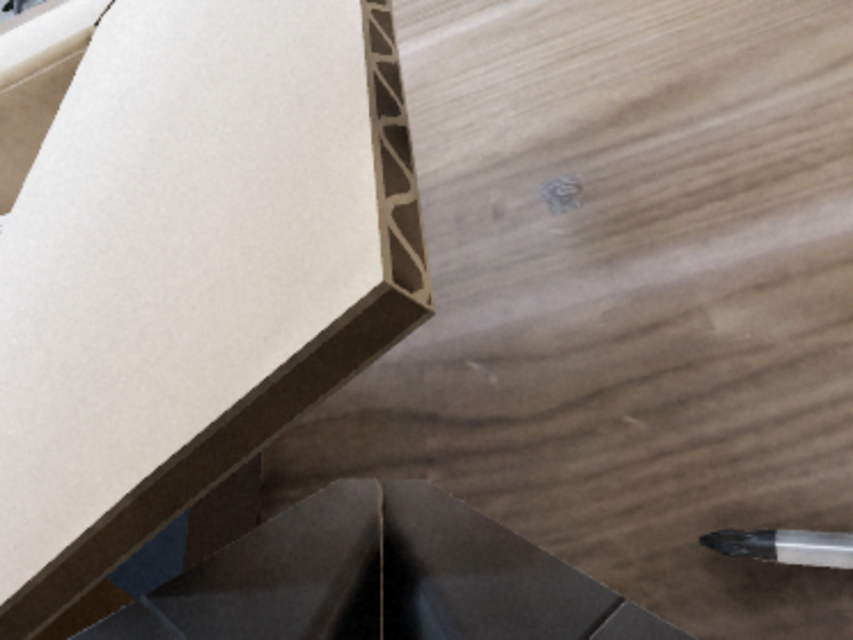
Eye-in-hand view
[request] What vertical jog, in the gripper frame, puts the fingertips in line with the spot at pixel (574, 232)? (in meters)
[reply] up: 0.015
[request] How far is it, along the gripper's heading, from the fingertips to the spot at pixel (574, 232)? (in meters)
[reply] 0.168
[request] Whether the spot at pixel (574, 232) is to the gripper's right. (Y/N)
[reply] Y
